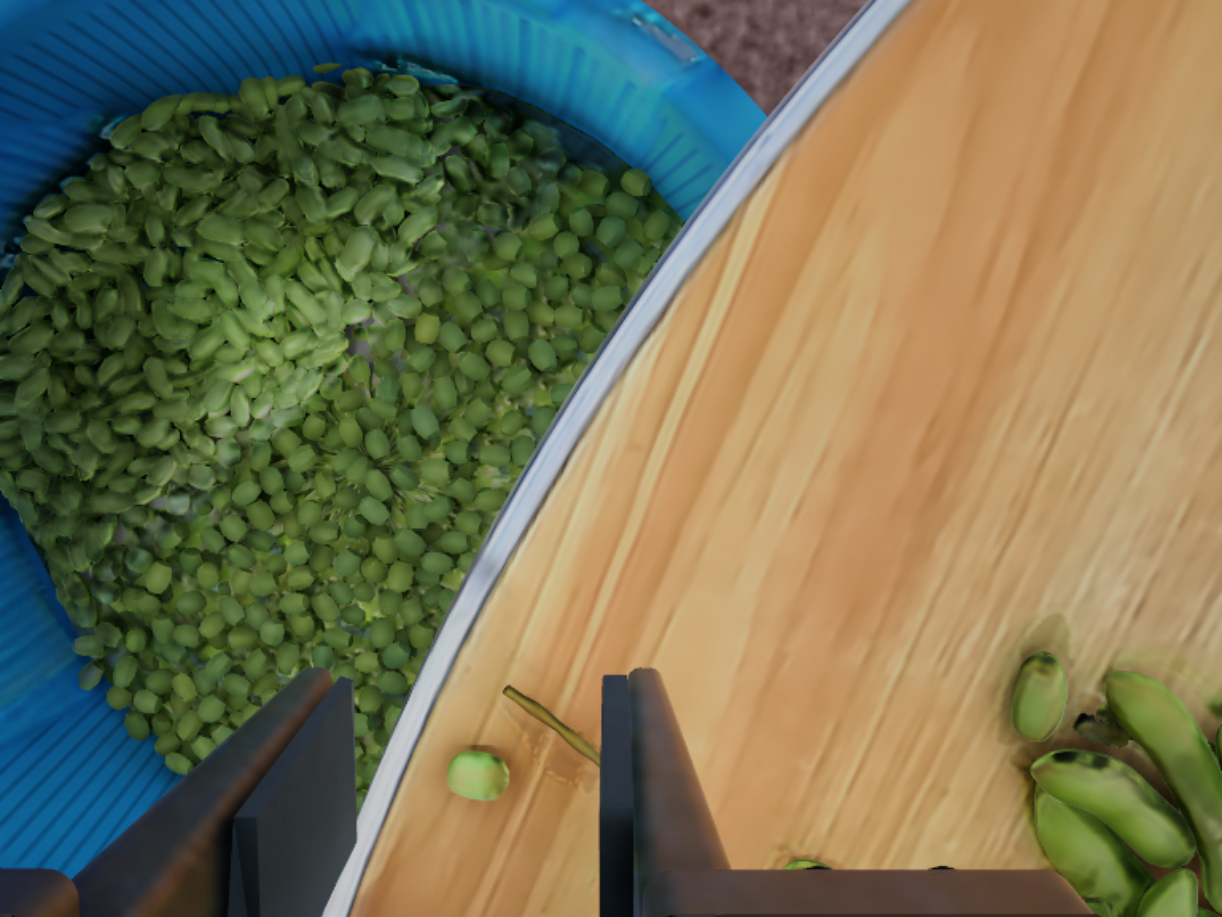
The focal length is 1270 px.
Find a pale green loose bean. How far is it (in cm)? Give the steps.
Pixel: (478, 772)
Edges: (447, 771), (509, 779)
Span in pixels = √((509 - 447)² + (779 - 771)²) = 63 px
Real span ≈ 1.4 cm
Distance = focal length · real span / span in pixels = 1270 · 1.4 / 63 = 28.2 cm
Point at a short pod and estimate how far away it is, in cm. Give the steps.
Pixel: (1030, 715)
Edges: (1039, 652), (1039, 741)
Span in pixels = 741 - 652 = 89 px
Real span ≈ 1.9 cm
Distance = focal length · real span / span in pixels = 1270 · 1.9 / 89 = 27.1 cm
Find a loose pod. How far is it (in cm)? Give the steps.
Pixel: (1152, 823)
Edges: (1048, 753), (1194, 852)
Span in pixels = √((1194 - 1048)² + (852 - 753)²) = 176 px
Real span ≈ 3.9 cm
Distance = focal length · real span / span in pixels = 1270 · 3.9 / 176 = 28.1 cm
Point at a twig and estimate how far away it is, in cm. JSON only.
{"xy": [579, 747], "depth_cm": 28.0}
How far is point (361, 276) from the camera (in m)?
0.54
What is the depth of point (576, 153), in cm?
53.2
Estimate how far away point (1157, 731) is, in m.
0.27
